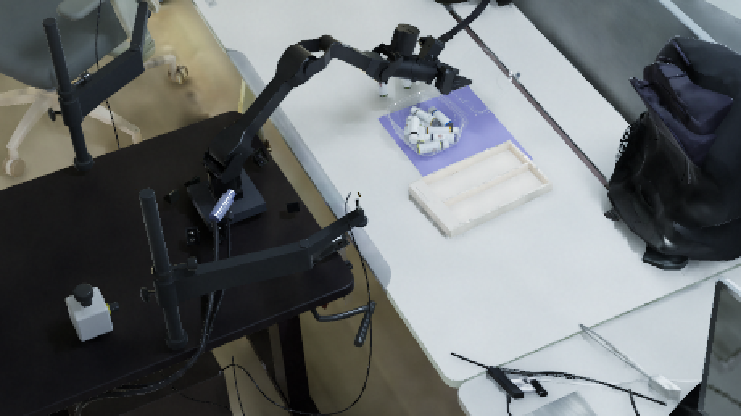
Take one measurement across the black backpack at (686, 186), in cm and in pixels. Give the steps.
Actual span ~ 51.5 cm
Endpoints: (673, 270), (709, 42)
Span in pixels = sqrt((709 - 673)**2 + (270 - 42)**2) = 231 px
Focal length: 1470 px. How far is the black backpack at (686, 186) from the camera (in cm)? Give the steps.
Depth = focal length * actual span / span in pixels = 1470 * 51.5 / 231 = 327.7 cm
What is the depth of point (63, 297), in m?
3.217
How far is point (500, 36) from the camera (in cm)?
390.0
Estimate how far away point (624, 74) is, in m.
3.585
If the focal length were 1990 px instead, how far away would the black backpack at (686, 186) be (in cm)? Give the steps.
Depth = focal length * actual span / span in pixels = 1990 * 51.5 / 231 = 443.7 cm
